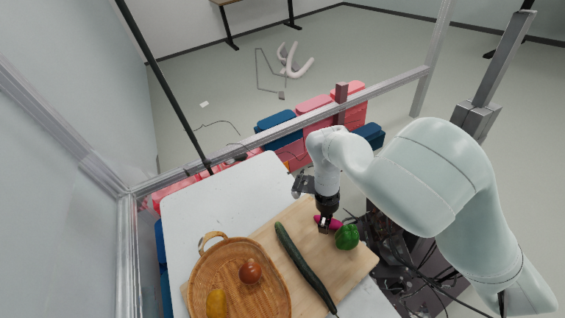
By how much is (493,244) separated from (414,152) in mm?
182

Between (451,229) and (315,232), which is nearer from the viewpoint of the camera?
(451,229)

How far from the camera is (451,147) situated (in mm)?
198

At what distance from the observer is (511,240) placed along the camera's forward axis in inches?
11.13

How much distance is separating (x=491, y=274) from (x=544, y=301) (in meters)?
0.205

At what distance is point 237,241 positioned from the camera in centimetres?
77.0

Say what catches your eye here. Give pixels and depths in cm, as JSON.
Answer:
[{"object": "green bell pepper", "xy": [349, 232], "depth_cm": 71.5}, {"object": "dark green cucumber", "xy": [327, 300], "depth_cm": 64.3}, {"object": "yellow brown potato", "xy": [219, 306], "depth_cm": 64.4}]

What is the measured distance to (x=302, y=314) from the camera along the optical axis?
650mm

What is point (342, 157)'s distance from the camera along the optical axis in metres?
0.349

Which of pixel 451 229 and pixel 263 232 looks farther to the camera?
pixel 263 232

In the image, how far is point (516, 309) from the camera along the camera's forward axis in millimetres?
403

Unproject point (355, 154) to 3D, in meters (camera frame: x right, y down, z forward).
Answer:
(0.110, -0.006, 0.340)

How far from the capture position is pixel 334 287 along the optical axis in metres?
0.687

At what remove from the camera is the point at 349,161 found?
322 mm

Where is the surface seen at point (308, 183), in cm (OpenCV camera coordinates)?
(7.9, 7.4, 68.5)

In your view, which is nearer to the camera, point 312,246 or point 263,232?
point 312,246

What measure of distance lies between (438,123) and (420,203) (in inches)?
3.04

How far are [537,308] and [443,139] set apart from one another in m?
0.446
